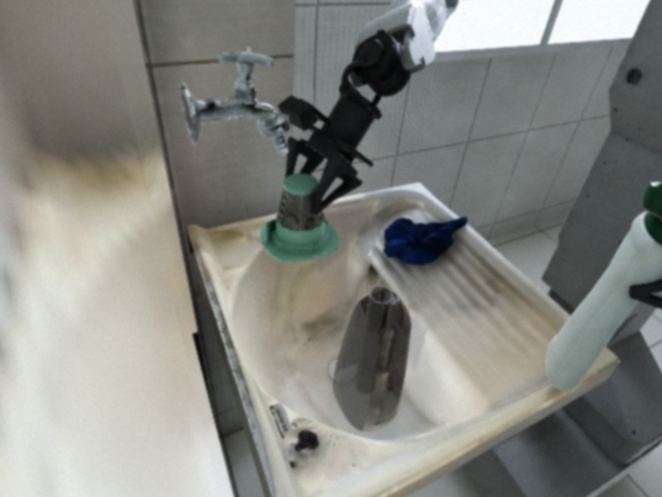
depth to the translucent dust cup at (376, 353) ... 588mm
the translucent dust cup at (376, 353) est. width ... 111mm
the chrome tap at (237, 101) depth ... 397mm
